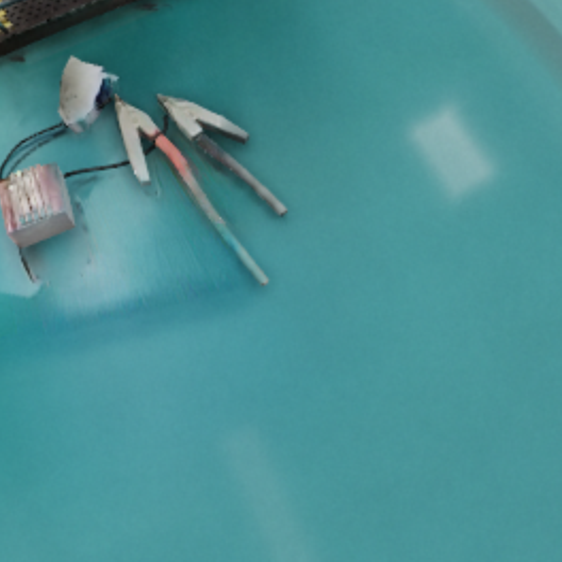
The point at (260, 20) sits 44.0 centimeters from the camera.
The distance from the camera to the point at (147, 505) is 31.7 centimeters.
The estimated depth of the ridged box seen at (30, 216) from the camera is 33.0 centimeters.
